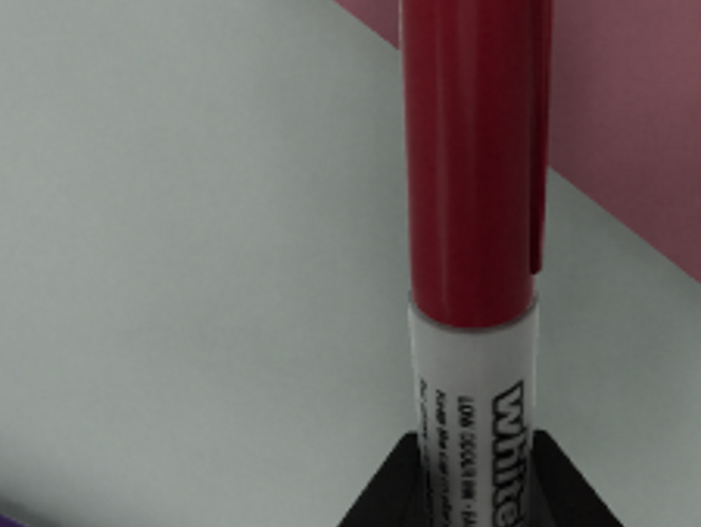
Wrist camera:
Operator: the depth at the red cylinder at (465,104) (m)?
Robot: Around 0.069 m
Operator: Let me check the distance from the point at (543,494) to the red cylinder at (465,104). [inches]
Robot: Around 1.9 in
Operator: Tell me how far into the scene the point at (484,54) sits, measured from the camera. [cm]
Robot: Around 6.6 cm
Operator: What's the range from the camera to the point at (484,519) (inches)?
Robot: Around 4.0 in
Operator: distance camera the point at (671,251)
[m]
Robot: Around 0.106 m
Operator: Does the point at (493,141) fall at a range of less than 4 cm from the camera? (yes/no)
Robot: No
